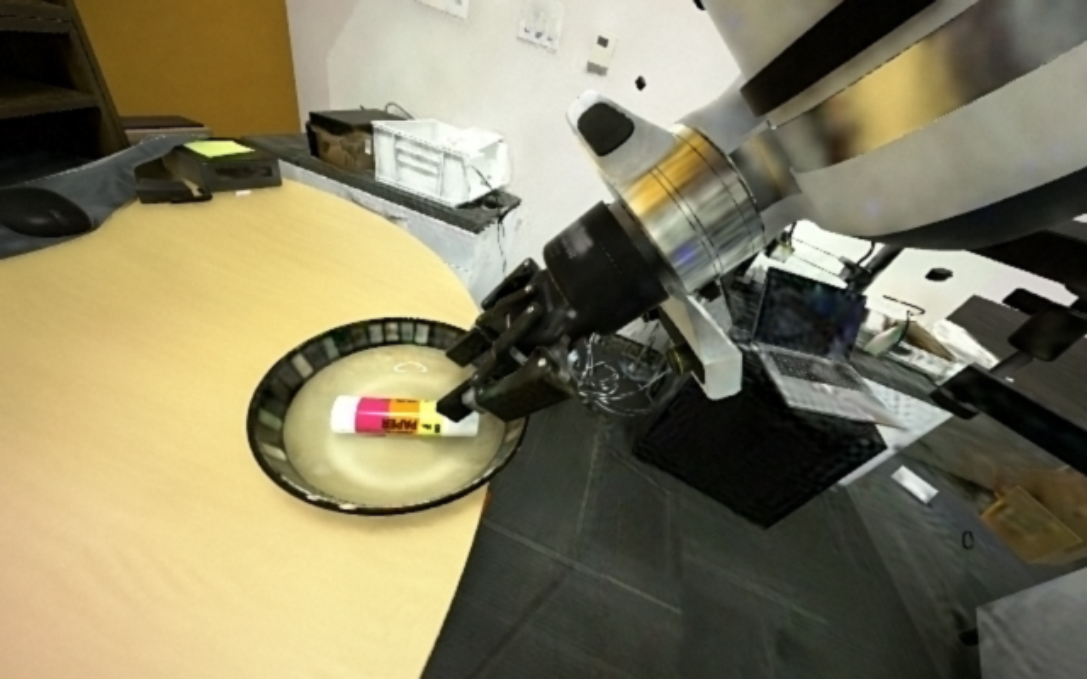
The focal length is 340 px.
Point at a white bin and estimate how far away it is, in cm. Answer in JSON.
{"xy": [437, 162], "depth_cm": 115.3}
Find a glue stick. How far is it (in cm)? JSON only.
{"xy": [371, 418], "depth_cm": 27.2}
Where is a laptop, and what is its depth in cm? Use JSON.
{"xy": [816, 321], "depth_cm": 107.0}
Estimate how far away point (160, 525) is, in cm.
21.7
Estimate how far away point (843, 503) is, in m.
1.424
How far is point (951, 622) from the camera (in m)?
1.135
